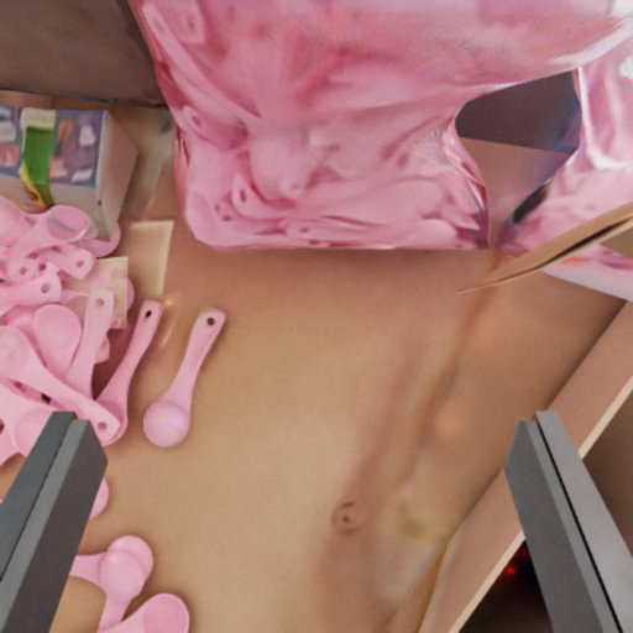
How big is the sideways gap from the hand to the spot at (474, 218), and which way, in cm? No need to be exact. 10 cm to the right or so.
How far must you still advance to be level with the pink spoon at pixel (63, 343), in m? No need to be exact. Looks like 0.22 m.
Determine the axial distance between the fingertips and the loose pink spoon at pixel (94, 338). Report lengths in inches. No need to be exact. 9 in or so.
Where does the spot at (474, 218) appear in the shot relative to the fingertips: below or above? The spot at (474, 218) appears above the fingertips in the shot.
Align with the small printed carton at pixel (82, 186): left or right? I'd say left.
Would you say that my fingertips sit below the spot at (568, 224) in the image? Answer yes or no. Yes.
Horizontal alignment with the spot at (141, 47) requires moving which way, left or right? From what I can see, left.
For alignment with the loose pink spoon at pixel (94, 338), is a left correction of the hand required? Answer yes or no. yes
